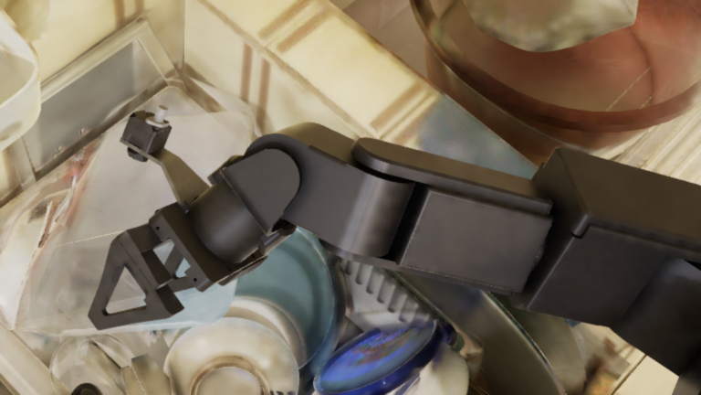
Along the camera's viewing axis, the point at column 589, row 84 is 143.9cm out.
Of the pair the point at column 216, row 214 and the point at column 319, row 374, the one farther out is the point at column 319, row 374.
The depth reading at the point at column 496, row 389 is 124.8cm.
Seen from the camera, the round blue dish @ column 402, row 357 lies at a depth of 117.6cm.
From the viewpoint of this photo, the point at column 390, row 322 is 125.0cm away.
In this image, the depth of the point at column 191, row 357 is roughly 112.5cm.
